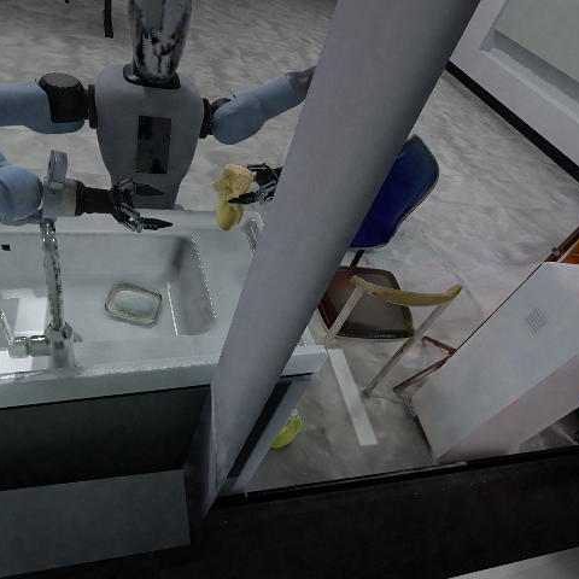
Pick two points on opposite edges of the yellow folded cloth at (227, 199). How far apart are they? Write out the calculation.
Real size ≈ 14.3 cm
Edge pixels: (220, 226), (237, 165)
Size in the image = sqrt((237 - 220)^2 + (226 - 165)^2) = 63 px
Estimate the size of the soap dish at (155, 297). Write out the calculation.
Real size ≈ 13.0 cm
Edge pixels: (108, 296), (159, 309)
Size in the image = sqrt((159 - 108)^2 + (309 - 296)^2) = 53 px
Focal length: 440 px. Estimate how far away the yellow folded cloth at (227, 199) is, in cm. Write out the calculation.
Depth = focal length * real size / size in the image = 440 * 14.3 / 63 = 99.9 cm
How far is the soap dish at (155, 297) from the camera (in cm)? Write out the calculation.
Depth = focal length * real size / size in the image = 440 * 13.0 / 53 = 107.9 cm
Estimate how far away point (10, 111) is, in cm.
97.3
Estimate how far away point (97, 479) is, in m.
1.095
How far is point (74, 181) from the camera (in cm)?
82.7
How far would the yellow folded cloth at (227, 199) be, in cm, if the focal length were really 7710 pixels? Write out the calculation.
Depth = focal length * real size / size in the image = 7710 * 14.3 / 63 = 1750.0 cm
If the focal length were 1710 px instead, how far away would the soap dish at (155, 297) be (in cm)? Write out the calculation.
Depth = focal length * real size / size in the image = 1710 * 13.0 / 53 = 419.4 cm
